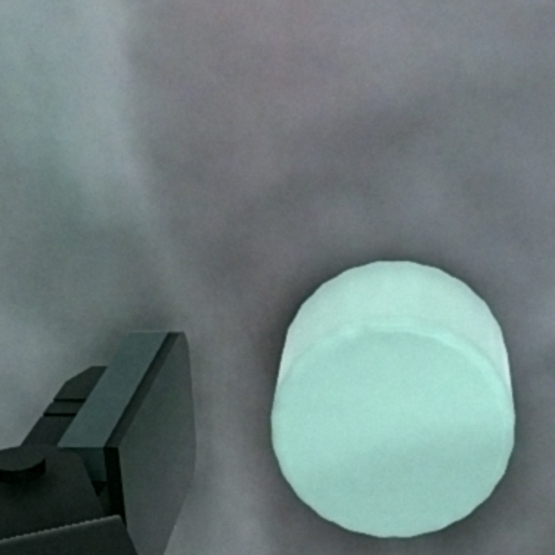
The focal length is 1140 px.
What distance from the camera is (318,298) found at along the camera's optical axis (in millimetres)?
158

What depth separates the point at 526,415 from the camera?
165mm

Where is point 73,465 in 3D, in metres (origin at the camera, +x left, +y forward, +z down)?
(0.020, 0.115, 0.019)

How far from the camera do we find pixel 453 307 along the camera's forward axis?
14.8cm

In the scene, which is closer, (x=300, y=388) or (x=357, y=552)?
(x=300, y=388)

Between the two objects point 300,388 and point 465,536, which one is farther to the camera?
point 465,536

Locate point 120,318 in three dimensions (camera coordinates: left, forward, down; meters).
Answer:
(0.022, 0.167, 0.006)

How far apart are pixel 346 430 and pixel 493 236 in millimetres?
35

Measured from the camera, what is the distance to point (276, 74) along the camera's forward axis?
15.4 centimetres

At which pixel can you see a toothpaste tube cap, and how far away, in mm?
(408,384), 142 mm

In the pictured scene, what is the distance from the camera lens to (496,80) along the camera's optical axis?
0.494 ft

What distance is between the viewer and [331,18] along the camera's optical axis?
0.151m

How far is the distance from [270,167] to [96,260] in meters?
0.028

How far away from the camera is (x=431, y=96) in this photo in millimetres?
152

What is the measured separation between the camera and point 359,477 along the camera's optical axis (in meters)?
0.147

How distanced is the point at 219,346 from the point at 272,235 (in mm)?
19

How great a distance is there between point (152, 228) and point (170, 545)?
5.1 cm
